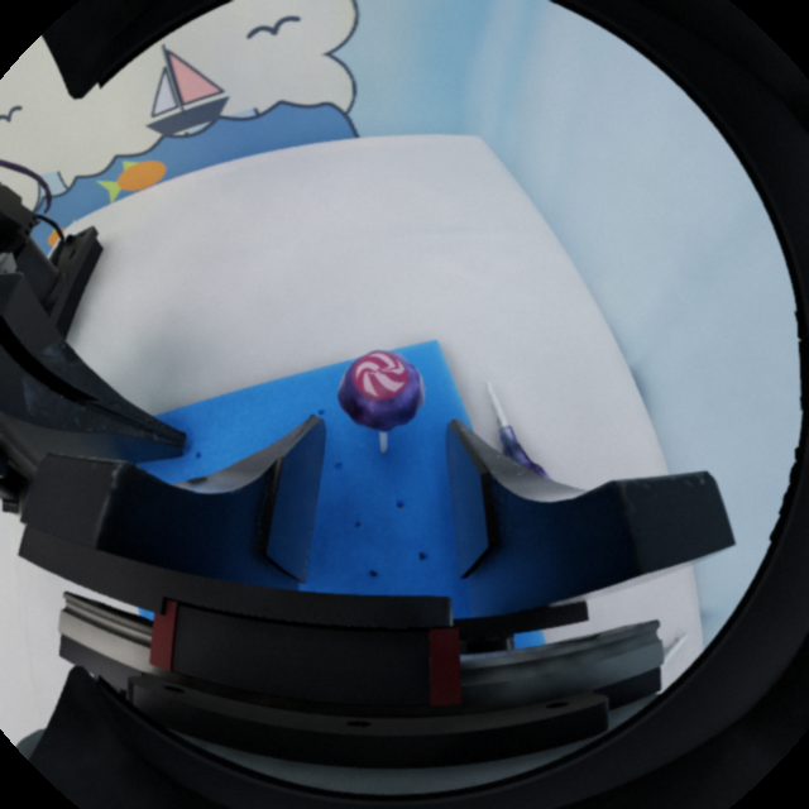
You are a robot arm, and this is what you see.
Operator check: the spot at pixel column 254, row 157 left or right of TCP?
left
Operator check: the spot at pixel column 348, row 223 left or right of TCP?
left
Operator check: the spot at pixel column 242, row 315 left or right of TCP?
left
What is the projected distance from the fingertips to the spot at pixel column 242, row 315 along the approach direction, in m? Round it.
0.10 m
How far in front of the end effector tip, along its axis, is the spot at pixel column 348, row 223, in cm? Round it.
19 cm
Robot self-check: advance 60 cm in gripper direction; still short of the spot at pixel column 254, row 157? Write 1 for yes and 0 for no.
0
